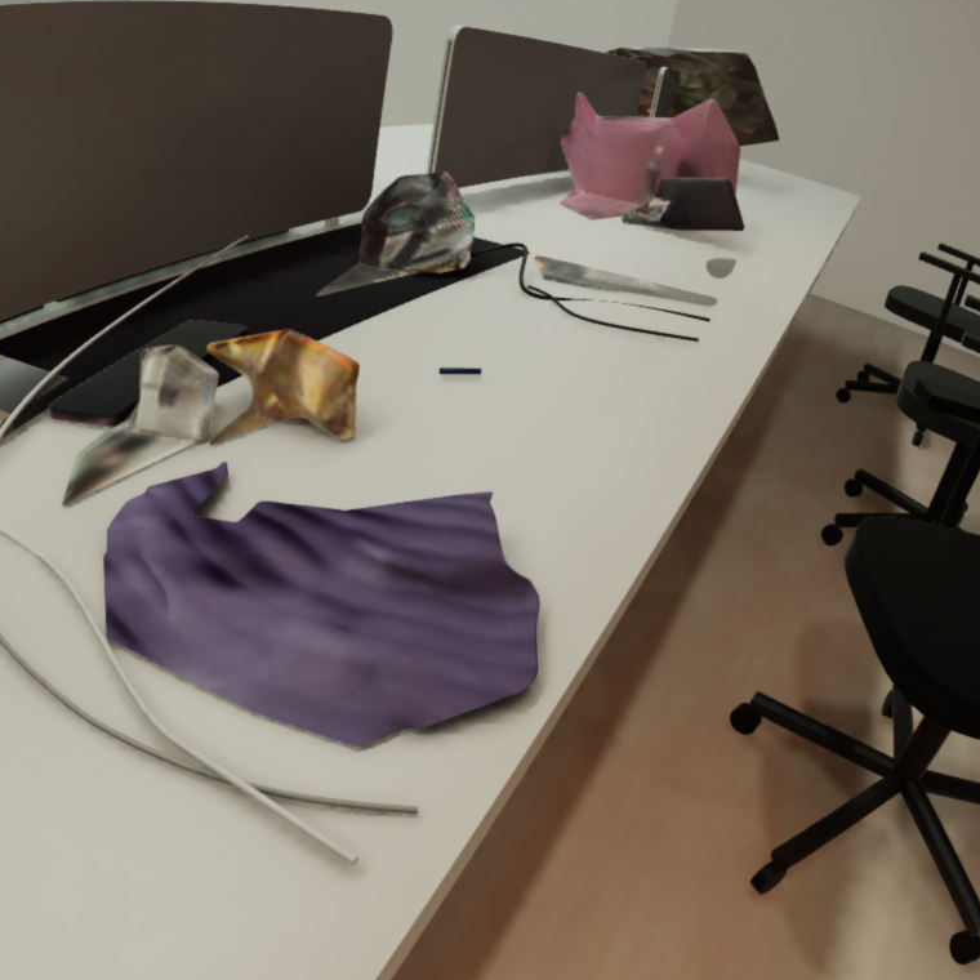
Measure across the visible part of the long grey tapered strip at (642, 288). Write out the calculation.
True size ≈ 26.8 cm
Endpoints: (536, 264), (714, 304)
Size in the image = √((714 - 536)² + (304 - 264)²) = 182 px
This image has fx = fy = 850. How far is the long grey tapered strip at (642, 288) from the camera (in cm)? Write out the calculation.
Distance = focal length · true size / size in the image = 850 · 26.8 / 182 = 125.2 cm
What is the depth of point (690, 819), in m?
1.361
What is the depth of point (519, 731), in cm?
43.6
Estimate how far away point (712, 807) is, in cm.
138.9
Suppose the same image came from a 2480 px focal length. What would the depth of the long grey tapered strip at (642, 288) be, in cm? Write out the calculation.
Distance = focal length · true size / size in the image = 2480 · 26.8 / 182 = 365.2 cm
